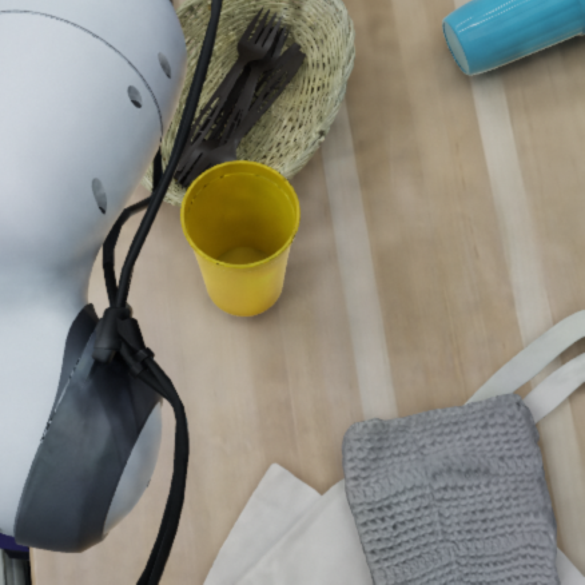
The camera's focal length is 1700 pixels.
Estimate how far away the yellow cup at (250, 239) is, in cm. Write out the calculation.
Physical size ≈ 8.2 cm
Opposite edges: (180, 221), (289, 250)
Size in pixels = √((289 − 180)² + (250 − 221)²) = 113 px
Distance from the camera = focal length × physical size / size in pixels = 1700 × 8.2 / 113 = 123.4 cm
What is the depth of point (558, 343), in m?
1.308
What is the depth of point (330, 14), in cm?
139.9
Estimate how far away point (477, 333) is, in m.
1.324
